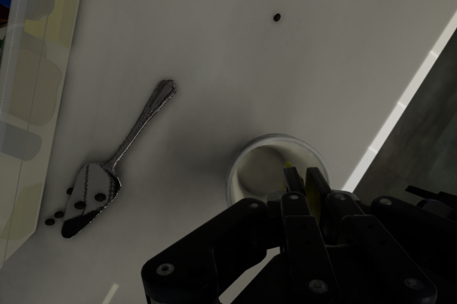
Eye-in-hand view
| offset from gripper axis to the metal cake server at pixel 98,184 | 200 millimeters to the left, then 66 millimeters down |
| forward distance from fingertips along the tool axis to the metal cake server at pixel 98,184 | 136 millimeters |
